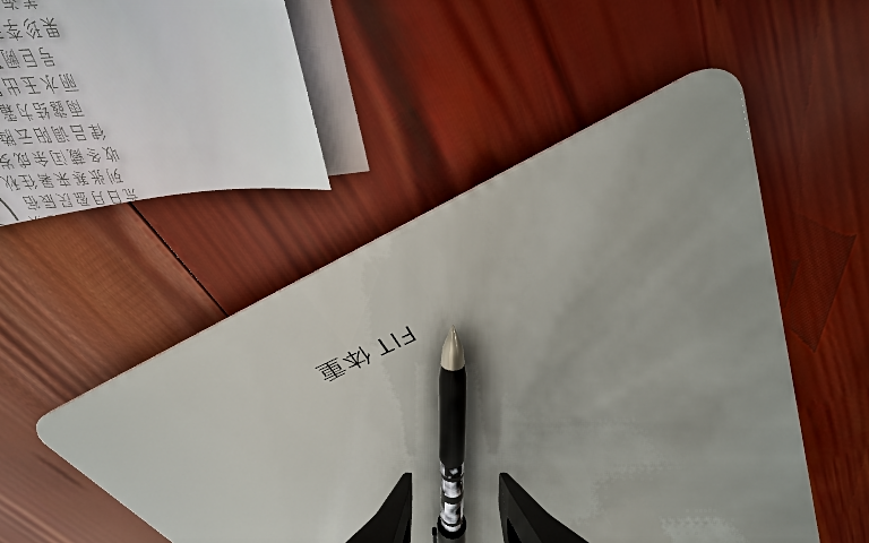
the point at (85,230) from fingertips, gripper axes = Left: 13.2 centimetres, up: 9.8 centimetres, forward: 0.6 centimetres.
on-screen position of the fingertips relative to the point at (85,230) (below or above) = Below.
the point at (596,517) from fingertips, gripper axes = Right: 6.4 centimetres, down: 2.9 centimetres, forward: 1.6 centimetres.
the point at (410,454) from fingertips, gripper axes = Left: 1.8 centimetres, up: 0.9 centimetres, forward: 0.7 centimetres.
